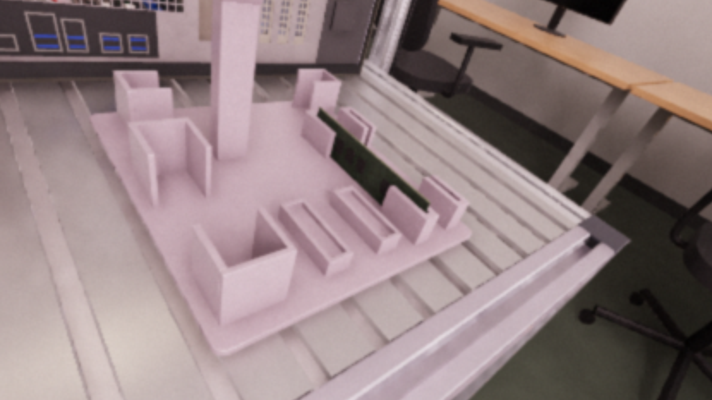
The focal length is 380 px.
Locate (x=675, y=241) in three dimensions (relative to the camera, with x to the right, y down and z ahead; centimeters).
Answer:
(105.3, 14.1, 124.0)

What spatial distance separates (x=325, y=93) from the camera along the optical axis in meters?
0.361

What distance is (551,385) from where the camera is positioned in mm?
1175

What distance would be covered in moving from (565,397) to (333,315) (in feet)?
4.225

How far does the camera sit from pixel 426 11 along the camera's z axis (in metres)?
1.591

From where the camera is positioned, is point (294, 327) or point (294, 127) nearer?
point (294, 327)

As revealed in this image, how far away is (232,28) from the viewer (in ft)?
0.765

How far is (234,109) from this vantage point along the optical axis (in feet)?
0.872

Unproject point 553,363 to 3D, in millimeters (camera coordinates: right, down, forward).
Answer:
(671, 559, 1250)

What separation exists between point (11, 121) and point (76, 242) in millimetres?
146

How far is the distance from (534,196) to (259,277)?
311 mm

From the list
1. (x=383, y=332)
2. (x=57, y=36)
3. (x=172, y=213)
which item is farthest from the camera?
(x=57, y=36)

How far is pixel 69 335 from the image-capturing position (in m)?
0.164

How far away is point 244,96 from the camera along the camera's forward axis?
0.870 ft

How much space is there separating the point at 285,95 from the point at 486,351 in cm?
31.9

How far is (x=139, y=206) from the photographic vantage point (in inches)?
8.93

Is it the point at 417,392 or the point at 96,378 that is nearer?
the point at 96,378

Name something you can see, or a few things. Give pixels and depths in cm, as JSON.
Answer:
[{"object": "ram module", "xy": [373, 169], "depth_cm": 29.1}, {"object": "parts holder", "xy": [268, 224], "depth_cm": 19.0}]
